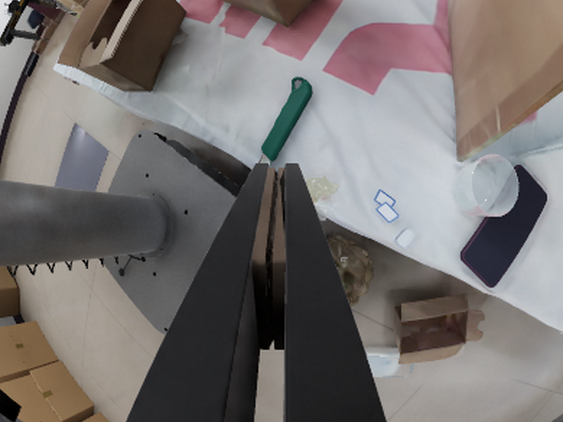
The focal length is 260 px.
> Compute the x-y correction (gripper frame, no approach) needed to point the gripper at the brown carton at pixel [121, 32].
Left: 0.255 m, then up: 0.150 m.
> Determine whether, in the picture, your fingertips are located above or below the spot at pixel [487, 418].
Above.
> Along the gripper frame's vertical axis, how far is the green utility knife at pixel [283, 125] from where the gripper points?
Down: 0.016 m.
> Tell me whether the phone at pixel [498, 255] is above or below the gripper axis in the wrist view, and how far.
Down: 0.141 m.
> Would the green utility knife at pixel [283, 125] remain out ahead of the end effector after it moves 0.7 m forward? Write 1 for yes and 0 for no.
0
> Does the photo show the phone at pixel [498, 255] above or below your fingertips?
Below.
